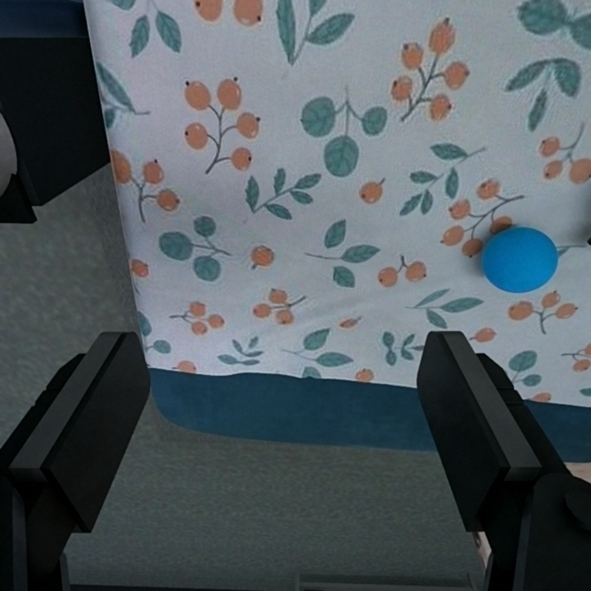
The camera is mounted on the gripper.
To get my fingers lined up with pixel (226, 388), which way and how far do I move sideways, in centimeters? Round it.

Maybe 9 cm left.

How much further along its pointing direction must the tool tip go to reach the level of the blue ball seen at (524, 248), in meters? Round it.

The blue ball seen at (524, 248) is 0.23 m ahead.

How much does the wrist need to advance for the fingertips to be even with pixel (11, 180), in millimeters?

Estimated 280 mm.

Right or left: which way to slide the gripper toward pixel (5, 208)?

Left, no doubt.

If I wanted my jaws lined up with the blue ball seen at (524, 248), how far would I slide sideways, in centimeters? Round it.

21 cm right.

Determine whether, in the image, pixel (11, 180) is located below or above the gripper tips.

In the image, pixel (11, 180) is above the gripper tips.

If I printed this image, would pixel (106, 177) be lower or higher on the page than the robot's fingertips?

Pixel (106, 177) is higher in the image.

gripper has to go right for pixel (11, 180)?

no

